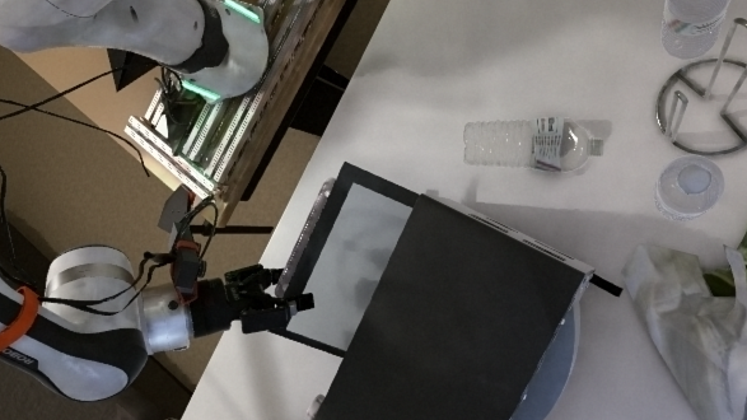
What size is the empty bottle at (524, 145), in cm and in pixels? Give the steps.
Physical size: about 18.4 cm
Opposite edges: (464, 145), (604, 145)
Size in pixels = 604 - 464 = 140 px
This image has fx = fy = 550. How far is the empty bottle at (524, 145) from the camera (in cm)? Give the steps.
Distance = focal length * physical size / size in pixels = 550 * 18.4 / 140 = 72.3 cm
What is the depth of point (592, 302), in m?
0.754
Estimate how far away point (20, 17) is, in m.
0.663
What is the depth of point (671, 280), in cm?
70.1
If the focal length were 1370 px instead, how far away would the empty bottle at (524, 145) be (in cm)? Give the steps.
Distance = focal length * physical size / size in pixels = 1370 * 18.4 / 140 = 180.1 cm
